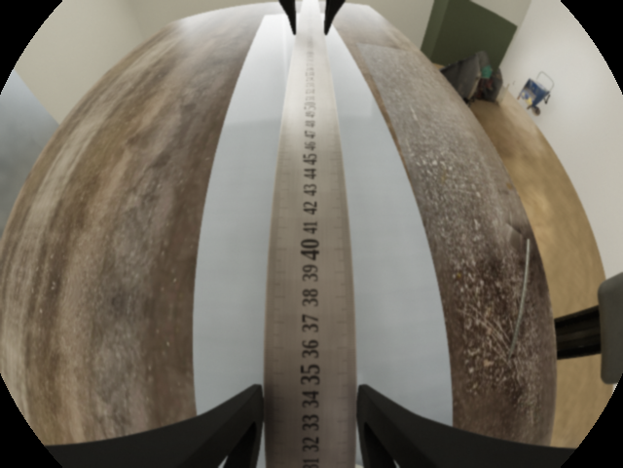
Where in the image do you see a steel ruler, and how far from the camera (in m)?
(310, 257), 0.096 m

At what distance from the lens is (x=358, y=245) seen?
0.575 ft

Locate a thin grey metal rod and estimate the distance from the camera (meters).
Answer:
[525,276], 0.162 meters

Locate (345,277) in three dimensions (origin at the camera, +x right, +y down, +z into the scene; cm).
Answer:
(1.3, 1.7, 9.3)

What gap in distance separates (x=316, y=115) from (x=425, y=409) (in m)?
0.215

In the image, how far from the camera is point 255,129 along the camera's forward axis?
9.06 inches

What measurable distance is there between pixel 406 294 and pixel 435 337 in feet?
0.134

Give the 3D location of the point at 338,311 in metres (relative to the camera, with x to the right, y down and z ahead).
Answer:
(0.010, 0.030, 0.087)

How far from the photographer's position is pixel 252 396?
2.28 inches

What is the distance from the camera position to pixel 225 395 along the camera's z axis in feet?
0.413

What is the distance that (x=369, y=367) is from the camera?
5.41 inches

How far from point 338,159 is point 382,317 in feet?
0.357

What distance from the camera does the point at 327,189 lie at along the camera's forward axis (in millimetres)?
110

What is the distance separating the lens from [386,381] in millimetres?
132

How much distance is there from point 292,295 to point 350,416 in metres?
0.054

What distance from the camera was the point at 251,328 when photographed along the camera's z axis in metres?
0.148

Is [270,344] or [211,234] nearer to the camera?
[270,344]

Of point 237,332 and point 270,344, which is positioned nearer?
point 270,344

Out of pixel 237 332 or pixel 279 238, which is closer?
pixel 279 238
